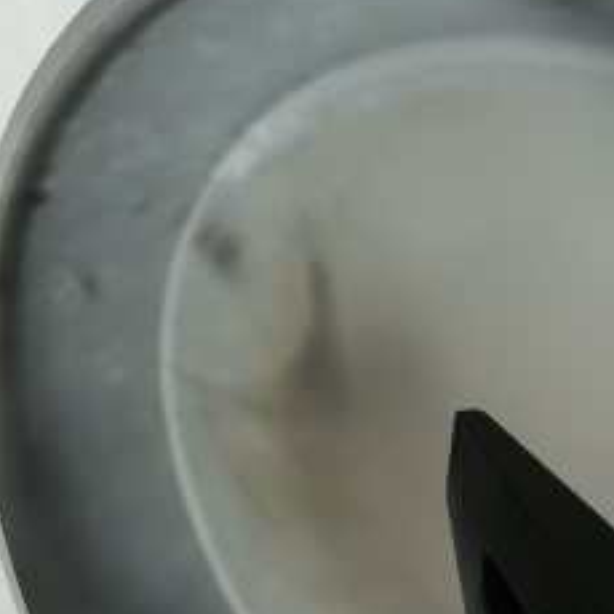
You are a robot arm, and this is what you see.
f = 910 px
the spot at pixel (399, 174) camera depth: 190 millimetres
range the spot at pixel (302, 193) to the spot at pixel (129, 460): 99 millimetres
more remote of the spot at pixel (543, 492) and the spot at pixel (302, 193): The spot at pixel (302, 193)
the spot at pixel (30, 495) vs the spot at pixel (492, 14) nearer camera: The spot at pixel (492, 14)
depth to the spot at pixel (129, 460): 258 millimetres
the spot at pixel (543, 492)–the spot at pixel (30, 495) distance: 188 millimetres
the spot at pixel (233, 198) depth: 219 millimetres
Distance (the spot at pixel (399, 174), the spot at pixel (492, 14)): 40 millimetres
